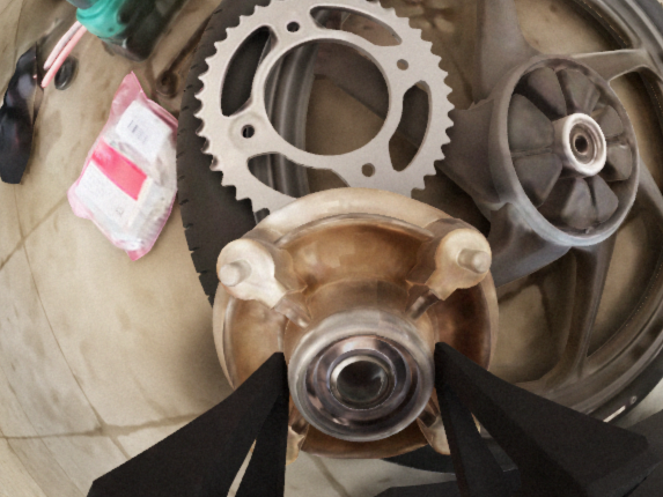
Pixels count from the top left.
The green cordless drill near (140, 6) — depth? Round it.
The green cordless drill near (140, 6) sits about 19 centimetres away.
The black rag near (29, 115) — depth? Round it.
The black rag near (29, 115) sits about 25 centimetres away.
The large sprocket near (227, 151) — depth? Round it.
The large sprocket near (227, 151) sits about 17 centimetres away.
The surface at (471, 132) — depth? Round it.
The surface at (471, 132) sits about 19 centimetres away.
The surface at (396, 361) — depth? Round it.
The surface at (396, 361) sits about 10 centimetres away.
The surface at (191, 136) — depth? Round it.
The surface at (191, 136) sits about 18 centimetres away.
